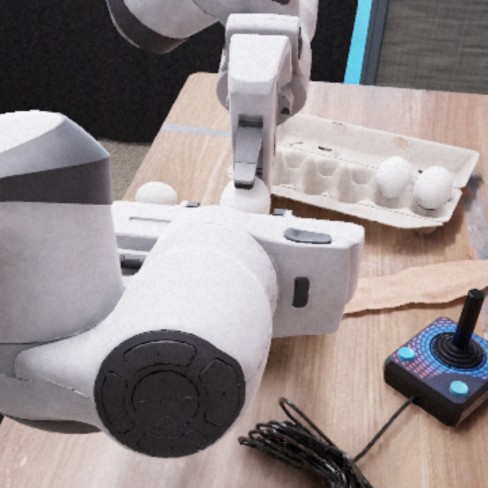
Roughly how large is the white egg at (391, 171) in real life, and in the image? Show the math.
Actual size ≈ 4.6 cm
Endpoints: (386, 160), (402, 192)
Size in the image = sqrt((402 - 386)^2 + (192 - 160)^2) = 36 px
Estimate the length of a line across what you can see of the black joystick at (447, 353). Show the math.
Actual size ≈ 8.8 cm
Endpoints: (425, 326), (484, 399)
Size in the image = sqrt((484 - 425)^2 + (399 - 326)^2) = 94 px
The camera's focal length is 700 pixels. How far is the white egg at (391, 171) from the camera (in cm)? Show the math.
Depth = focal length * actual size / size in the image = 700 * 4.6 / 36 = 89.4 cm
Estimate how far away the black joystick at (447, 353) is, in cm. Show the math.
Depth = focal length * actual size / size in the image = 700 * 8.8 / 94 = 65.5 cm
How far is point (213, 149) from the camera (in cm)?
107.2
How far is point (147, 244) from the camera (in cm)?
49.8
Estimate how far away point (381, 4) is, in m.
2.24
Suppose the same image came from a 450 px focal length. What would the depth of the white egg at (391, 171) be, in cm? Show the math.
Depth = focal length * actual size / size in the image = 450 * 4.6 / 36 = 57.5 cm
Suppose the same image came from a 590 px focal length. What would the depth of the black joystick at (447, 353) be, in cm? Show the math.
Depth = focal length * actual size / size in the image = 590 * 8.8 / 94 = 55.2 cm
